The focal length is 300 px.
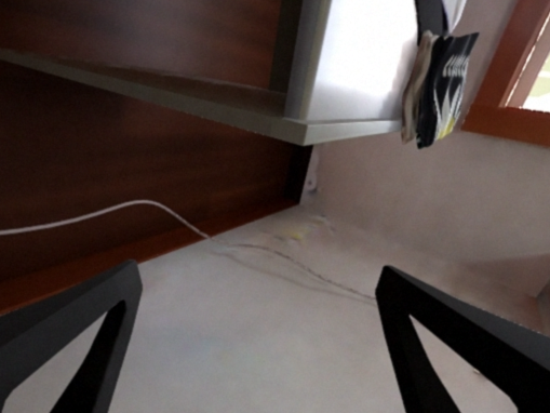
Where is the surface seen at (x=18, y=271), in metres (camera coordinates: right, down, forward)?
(-0.701, 0.183, 0.767)

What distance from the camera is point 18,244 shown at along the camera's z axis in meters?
0.75

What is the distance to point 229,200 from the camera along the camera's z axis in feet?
4.75

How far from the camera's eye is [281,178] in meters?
1.79

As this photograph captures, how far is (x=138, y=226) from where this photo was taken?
1.05m

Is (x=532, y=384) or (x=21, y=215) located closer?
(x=532, y=384)

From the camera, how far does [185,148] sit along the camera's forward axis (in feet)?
3.70

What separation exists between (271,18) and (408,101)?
100.0 centimetres

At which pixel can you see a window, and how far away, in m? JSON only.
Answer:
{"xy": [524, 52], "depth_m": 1.199}

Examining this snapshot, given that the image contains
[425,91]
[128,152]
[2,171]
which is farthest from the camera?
[128,152]

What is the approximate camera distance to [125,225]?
1.01 metres

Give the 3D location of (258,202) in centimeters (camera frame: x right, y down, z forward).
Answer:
(-10.2, -0.1, 166.9)

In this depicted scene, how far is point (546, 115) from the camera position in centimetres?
118.8

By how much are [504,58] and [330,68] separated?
126.8 cm

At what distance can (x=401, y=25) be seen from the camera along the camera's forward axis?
0.41 meters

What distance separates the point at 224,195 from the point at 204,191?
13.2 cm

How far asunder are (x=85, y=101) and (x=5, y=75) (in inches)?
6.60

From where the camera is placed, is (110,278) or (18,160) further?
(18,160)
